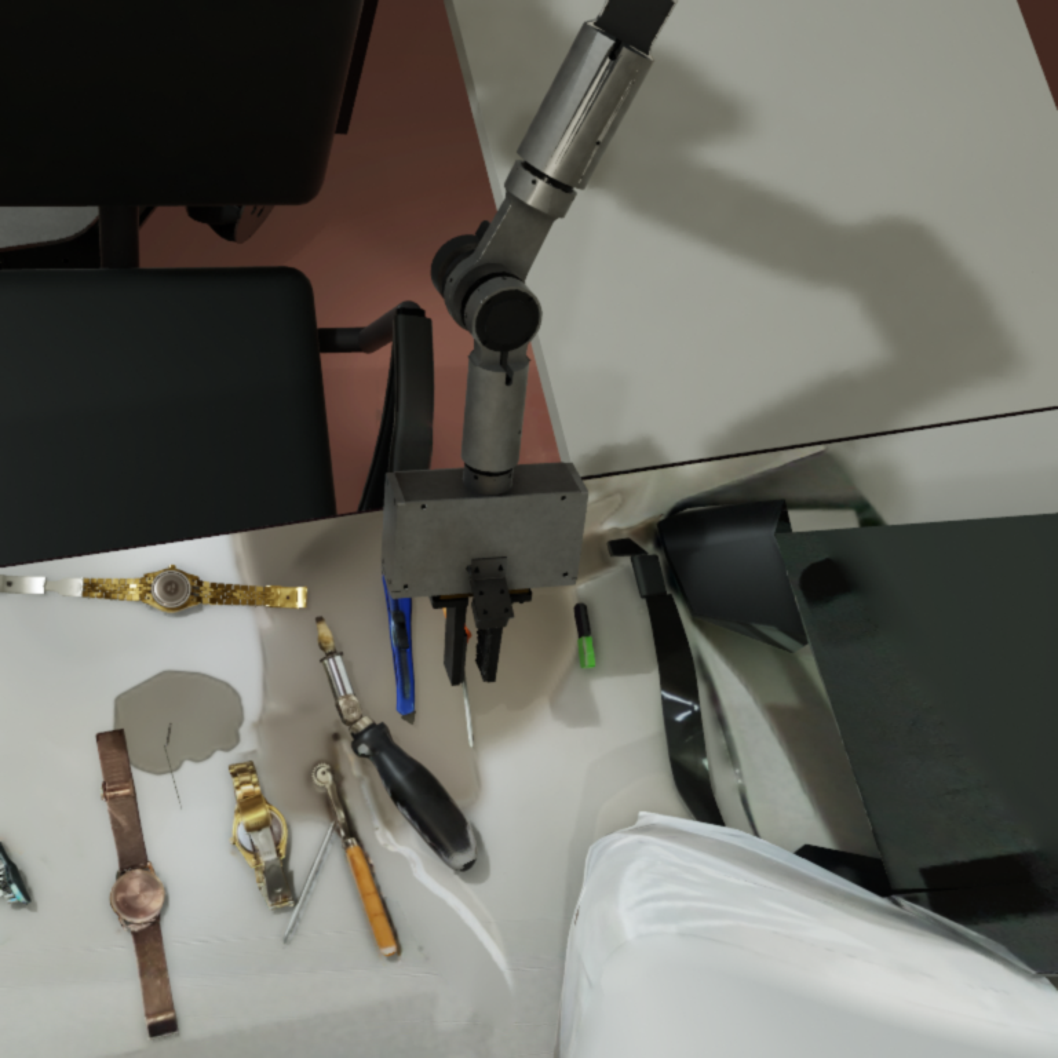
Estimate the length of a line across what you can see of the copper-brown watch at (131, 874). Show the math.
Actual span ≈ 22.7 cm
Edge pixels: (96, 733), (171, 1034)
Span in pixels = √((171 − 96)² + (1034 − 733)²) = 310 px
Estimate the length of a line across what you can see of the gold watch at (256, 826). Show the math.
Actual span ≈ 10.2 cm
Edge pixels: (251, 760), (263, 896)
Span in pixels = √((263 − 251)² + (896 − 760)²) = 137 px
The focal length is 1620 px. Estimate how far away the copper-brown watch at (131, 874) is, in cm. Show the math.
Distance from the camera = focal length × actual span ÷ span in pixels = 1620 × 22.7 ÷ 310 = 118.6 cm
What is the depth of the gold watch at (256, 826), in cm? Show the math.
Distance from the camera = focal length × actual span ÷ span in pixels = 1620 × 10.2 ÷ 137 = 120.6 cm
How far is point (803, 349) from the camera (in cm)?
147.3
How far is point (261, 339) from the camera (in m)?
1.68
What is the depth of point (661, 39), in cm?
154.9
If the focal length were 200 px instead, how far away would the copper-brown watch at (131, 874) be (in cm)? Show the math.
Distance from the camera = focal length × actual span ÷ span in pixels = 200 × 22.7 ÷ 310 = 14.6 cm
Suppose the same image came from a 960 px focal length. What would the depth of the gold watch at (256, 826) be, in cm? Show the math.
Distance from the camera = focal length × actual span ÷ span in pixels = 960 × 10.2 ÷ 137 = 71.5 cm
